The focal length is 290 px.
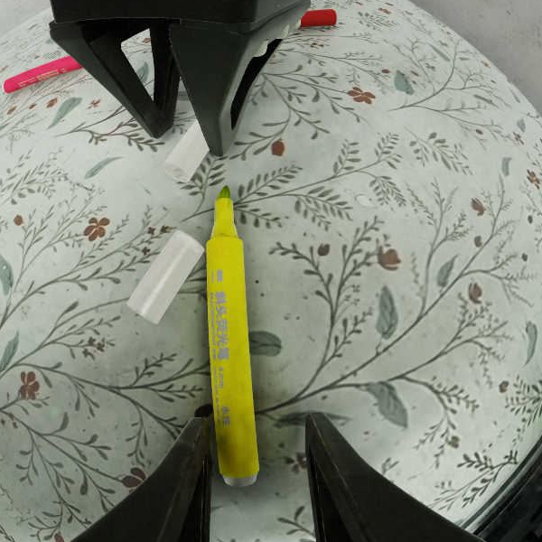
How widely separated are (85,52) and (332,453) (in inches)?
5.63

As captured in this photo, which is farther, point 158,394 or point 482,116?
point 482,116

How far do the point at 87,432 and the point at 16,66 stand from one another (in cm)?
36.8

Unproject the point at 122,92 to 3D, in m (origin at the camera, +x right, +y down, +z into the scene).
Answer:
(-0.057, -0.069, 0.086)

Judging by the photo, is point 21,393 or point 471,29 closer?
point 21,393

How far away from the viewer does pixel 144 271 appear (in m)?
0.120

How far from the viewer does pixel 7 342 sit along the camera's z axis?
104 millimetres

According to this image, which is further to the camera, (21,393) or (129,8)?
(21,393)

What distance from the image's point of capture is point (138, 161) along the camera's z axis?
137mm

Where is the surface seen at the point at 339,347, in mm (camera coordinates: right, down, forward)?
(29, 32, 117)

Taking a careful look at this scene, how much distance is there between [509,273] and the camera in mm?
134

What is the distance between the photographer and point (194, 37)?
52 mm

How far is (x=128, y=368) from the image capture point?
4.26 inches

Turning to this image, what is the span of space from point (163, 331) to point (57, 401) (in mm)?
67

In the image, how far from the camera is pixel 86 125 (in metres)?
0.144

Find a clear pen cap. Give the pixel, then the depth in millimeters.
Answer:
(173, 273), 107 millimeters

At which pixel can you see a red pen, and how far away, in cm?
(54, 67), 14.8 cm

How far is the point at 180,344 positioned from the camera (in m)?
0.113

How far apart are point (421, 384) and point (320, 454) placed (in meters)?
0.071

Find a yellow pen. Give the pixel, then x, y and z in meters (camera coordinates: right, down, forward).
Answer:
(227, 422), at (-0.015, 0.053, 0.092)
